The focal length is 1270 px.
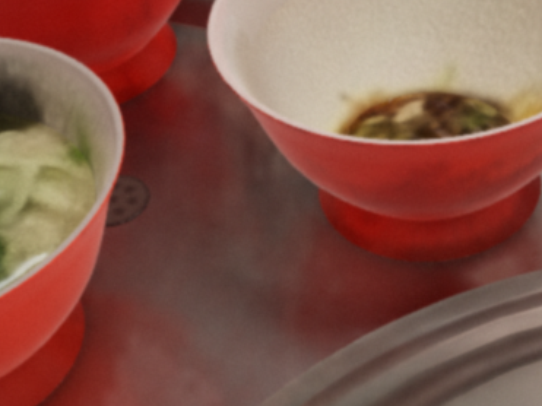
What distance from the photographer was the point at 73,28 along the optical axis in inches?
23.73

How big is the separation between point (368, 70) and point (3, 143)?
18.0 centimetres

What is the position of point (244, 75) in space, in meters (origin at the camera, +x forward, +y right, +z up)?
(0.541, -0.011, 0.055)

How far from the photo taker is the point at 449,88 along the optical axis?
0.61m

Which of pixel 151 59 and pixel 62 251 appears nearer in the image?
pixel 62 251

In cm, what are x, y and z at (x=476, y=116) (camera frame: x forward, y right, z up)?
(58.5, 9.6, 4.0)

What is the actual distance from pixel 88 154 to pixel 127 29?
0.12 meters

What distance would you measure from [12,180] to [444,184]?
17.3 cm

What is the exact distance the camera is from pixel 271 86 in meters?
0.57

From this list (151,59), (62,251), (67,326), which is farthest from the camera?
(151,59)

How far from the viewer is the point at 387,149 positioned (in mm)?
468

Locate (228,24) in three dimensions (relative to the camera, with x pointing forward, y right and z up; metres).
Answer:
(0.548, -0.018, 0.077)

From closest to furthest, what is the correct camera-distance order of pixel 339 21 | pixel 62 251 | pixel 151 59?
pixel 62 251 < pixel 339 21 < pixel 151 59

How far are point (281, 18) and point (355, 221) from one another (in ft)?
0.33

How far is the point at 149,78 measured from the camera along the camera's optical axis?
677 millimetres

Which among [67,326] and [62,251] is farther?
[67,326]

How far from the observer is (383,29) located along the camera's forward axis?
0.61m

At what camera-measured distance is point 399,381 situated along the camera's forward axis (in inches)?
17.49

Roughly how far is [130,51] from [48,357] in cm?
18.6

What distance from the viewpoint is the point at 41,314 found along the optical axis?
468 mm

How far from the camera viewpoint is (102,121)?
508mm

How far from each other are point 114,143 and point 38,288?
2.68 inches
